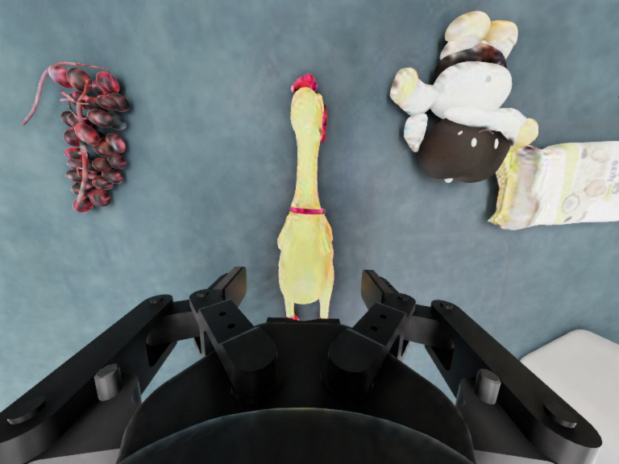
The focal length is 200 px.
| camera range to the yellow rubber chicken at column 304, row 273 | 21 centimetres |
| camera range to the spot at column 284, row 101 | 24 centimetres |
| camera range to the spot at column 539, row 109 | 25 centimetres |
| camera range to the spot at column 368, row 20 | 22 centimetres |
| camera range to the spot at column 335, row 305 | 29 centimetres |
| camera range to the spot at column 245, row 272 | 14 centimetres |
